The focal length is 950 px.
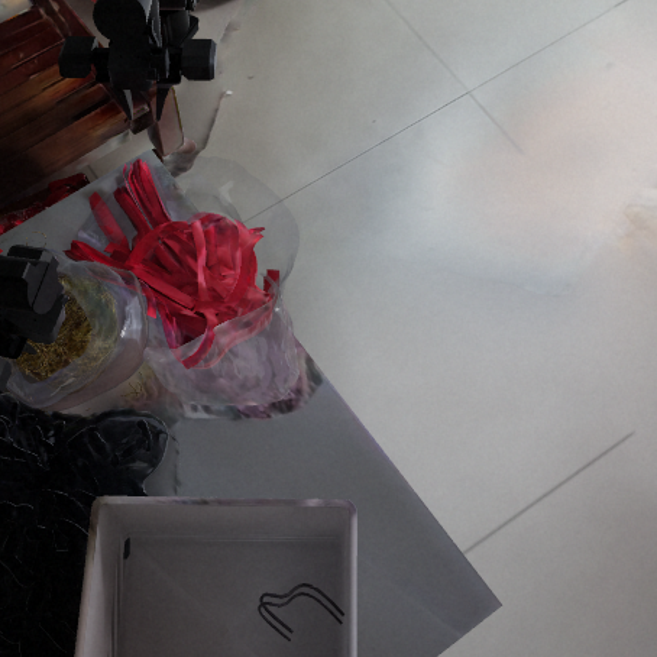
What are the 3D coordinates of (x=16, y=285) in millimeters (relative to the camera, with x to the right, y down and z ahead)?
(-326, -45, 971)

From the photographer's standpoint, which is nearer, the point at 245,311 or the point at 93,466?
the point at 93,466

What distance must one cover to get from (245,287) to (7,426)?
35.2 cm

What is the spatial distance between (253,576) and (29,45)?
115.8 cm

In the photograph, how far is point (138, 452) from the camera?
1.17 m

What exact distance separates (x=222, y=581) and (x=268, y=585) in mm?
57

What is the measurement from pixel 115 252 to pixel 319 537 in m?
0.48

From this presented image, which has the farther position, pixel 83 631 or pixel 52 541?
pixel 52 541

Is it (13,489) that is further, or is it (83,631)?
(13,489)

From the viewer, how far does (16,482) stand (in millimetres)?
1117

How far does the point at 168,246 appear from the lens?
1298 mm

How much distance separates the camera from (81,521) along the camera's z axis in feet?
3.71

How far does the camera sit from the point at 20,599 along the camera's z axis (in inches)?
42.94

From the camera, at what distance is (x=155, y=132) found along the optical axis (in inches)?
71.44

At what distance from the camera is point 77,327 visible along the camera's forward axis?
3.996 feet

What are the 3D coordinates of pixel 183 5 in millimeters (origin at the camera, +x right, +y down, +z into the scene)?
(-209, -464, 1345)

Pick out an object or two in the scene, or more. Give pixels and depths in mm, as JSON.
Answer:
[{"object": "white box", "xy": [230, 625], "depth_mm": 1129}]

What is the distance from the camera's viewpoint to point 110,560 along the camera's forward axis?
1049 mm
